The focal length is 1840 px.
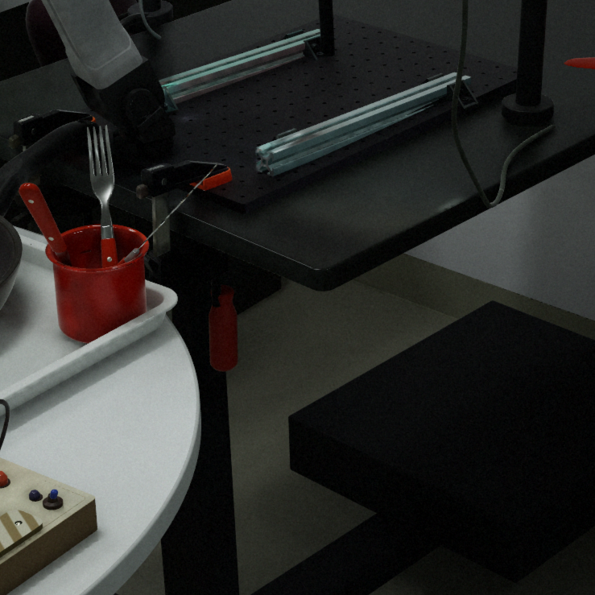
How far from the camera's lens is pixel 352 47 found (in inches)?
84.59

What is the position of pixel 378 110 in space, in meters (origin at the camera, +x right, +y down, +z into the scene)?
(0.085, -0.196, 1.925)

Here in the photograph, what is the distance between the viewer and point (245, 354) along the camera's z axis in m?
3.147

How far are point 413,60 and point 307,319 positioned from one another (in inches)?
47.38

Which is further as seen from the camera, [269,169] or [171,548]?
[171,548]

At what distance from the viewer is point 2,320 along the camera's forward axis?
168.5 centimetres

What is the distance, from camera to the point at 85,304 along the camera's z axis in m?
1.618

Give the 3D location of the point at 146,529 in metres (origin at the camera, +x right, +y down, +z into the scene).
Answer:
(-0.115, 0.175, 1.390)

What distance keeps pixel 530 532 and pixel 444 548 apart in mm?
341

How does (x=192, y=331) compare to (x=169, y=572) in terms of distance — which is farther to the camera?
(x=169, y=572)

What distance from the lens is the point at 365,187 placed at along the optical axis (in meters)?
1.833

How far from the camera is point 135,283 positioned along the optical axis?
163.0cm

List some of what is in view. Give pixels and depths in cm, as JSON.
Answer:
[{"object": "fork", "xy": [101, 188], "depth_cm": 168.0}, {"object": "red handled utensil", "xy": [39, 208], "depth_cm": 155.7}]

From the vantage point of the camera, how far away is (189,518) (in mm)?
2096

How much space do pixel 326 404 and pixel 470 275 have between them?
721mm

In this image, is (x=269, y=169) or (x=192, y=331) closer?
(x=269, y=169)

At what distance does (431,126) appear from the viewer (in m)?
1.959

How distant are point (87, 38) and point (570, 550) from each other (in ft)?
3.886
